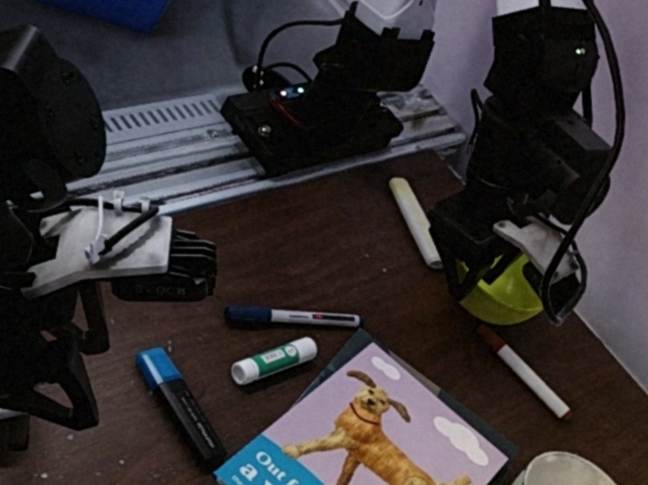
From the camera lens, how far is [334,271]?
45.48 inches

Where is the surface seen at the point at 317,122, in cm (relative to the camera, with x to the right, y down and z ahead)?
(-0.6, -12.0, 121.2)

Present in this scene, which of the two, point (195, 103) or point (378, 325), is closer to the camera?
point (378, 325)

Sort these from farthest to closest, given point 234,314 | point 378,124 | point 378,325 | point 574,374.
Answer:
1. point 378,124
2. point 574,374
3. point 378,325
4. point 234,314

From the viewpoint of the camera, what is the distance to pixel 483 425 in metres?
1.050

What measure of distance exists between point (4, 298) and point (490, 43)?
0.874 meters

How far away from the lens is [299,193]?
1.209m

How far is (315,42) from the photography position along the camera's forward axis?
4.604 ft

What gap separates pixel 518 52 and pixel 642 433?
434 millimetres

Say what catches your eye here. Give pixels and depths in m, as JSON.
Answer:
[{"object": "black highlighter", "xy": [198, 445], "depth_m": 0.929}, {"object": "white marker", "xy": [314, 318], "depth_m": 1.084}, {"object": "pale yellow highlighter", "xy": [408, 201], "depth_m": 1.259}]

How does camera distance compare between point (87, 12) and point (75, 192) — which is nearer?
point (75, 192)

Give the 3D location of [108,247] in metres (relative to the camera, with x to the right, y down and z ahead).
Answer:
(-0.106, 0.003, 0.600)

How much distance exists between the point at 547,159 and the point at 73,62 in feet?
1.582

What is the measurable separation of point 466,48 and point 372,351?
1.599 ft

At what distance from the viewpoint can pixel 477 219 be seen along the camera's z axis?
1081 millimetres

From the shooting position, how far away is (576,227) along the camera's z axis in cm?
92.2

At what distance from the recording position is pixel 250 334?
1.051 meters

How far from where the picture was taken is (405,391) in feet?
3.366
